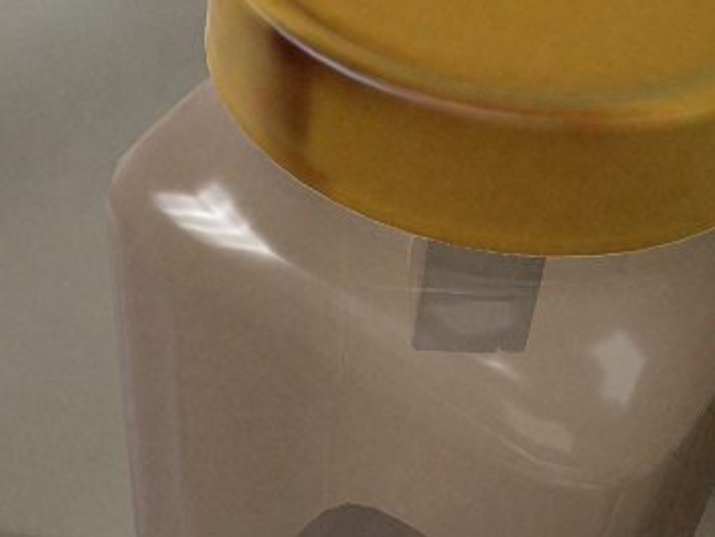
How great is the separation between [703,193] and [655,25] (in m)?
0.017

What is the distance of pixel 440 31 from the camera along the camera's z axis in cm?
13.5

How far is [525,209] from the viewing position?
13.3cm

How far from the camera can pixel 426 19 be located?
0.448 feet

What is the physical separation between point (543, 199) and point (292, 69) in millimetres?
27

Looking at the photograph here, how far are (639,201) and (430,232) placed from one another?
20 mm

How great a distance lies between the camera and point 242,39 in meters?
0.140

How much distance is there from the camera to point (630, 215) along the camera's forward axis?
0.135m

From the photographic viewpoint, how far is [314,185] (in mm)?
141

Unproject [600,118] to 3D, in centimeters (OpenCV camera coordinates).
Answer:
(2.2, -1.3, 12.7)

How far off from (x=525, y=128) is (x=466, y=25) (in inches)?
0.61

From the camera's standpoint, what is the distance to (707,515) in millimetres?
253

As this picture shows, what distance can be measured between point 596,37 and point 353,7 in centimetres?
2.4

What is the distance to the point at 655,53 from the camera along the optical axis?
0.135 metres

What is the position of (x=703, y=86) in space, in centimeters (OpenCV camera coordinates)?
(3.2, -1.7, 13.1)

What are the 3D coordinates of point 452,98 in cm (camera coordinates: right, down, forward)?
(0.9, -1.5, 12.7)

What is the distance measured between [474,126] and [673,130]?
0.018 m

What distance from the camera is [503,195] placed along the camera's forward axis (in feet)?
0.433
